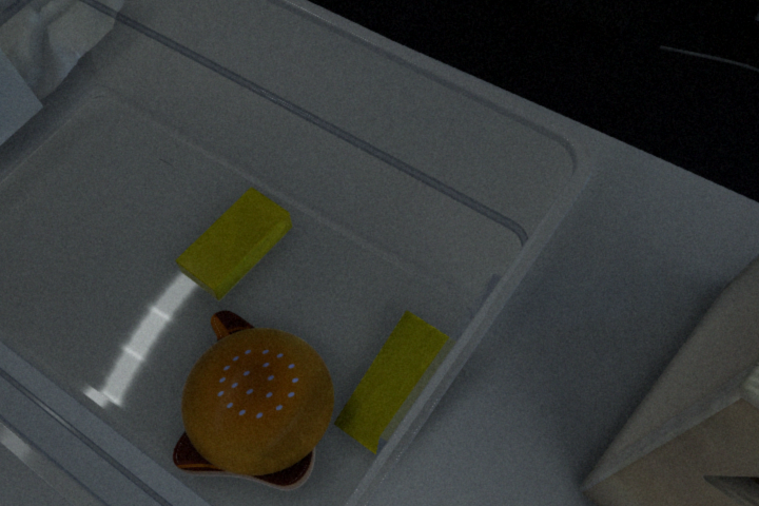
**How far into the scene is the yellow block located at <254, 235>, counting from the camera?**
0.334 m

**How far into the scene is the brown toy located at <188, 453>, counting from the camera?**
0.290 m

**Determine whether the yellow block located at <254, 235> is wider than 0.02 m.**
Yes

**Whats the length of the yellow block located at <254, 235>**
0.061 m

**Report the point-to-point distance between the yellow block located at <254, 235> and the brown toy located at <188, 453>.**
0.118 m

